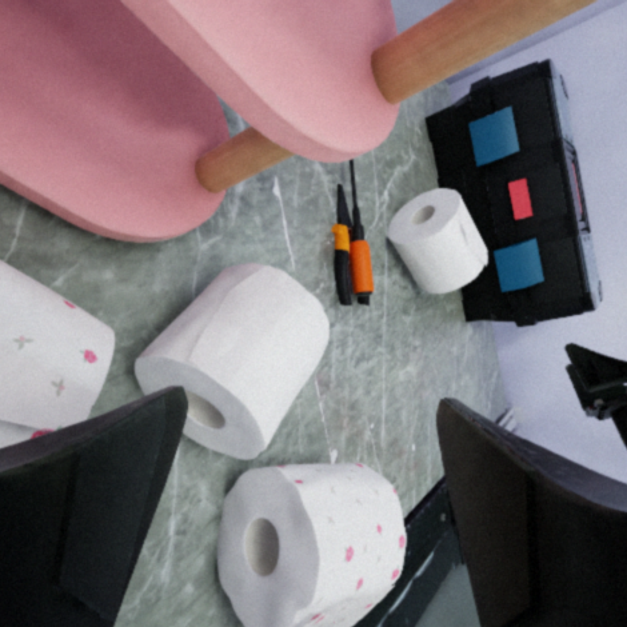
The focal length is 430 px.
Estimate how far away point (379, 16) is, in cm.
24.5
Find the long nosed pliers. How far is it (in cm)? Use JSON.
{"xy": [342, 251], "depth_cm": 50.0}
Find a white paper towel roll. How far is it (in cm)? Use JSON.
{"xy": [336, 562], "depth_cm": 28.7}
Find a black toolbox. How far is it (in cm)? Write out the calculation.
Location: (503, 172)
Edge pixels: (490, 77), (539, 321)
Apparent size = sqrt((539 - 490)^2 + (321 - 77)^2) = 249 px
Actual size: about 40.6 cm
Depth = focal length * actual size / apparent size = 430 * 40.6 / 249 = 70.1 cm
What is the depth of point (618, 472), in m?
0.89
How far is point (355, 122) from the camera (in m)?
0.21
